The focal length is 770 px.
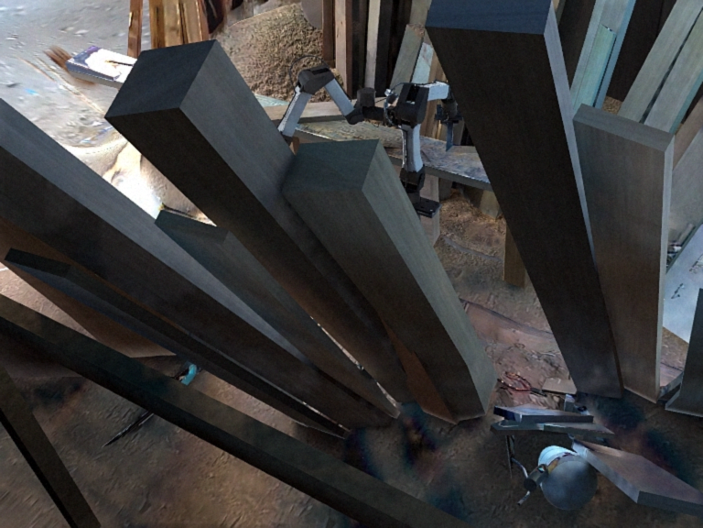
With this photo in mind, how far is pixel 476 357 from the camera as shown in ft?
8.092

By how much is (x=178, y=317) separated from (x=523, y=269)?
1712 mm

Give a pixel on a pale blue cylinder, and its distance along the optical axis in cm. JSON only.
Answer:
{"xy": [567, 470], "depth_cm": 224.4}

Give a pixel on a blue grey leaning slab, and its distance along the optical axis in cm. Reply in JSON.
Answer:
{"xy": [618, 13], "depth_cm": 284.2}

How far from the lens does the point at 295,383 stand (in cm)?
244.1

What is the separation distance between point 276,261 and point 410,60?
229.5 cm

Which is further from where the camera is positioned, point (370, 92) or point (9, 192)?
point (370, 92)

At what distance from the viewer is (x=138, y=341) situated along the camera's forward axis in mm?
3267

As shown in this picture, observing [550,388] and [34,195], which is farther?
[550,388]

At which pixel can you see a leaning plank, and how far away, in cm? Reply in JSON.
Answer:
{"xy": [341, 190], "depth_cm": 136.0}

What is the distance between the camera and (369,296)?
1.868 metres

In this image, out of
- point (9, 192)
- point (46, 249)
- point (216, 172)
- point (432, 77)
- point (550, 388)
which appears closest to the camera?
point (216, 172)

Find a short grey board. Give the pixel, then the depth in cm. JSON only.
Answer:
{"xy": [539, 416], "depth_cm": 249.9}

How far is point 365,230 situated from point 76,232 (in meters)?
0.593

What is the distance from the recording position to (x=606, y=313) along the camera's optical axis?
2.010 meters

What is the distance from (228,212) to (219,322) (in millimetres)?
670

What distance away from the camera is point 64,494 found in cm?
260.4

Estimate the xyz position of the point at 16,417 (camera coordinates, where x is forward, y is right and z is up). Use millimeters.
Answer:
(2322, -1011, -462)

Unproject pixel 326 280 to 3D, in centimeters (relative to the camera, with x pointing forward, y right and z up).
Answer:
(172.5, -5.6, -3.6)

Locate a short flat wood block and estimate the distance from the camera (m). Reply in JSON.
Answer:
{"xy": [550, 382], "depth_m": 2.935}

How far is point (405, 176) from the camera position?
2826mm

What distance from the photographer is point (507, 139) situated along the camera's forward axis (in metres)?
1.332
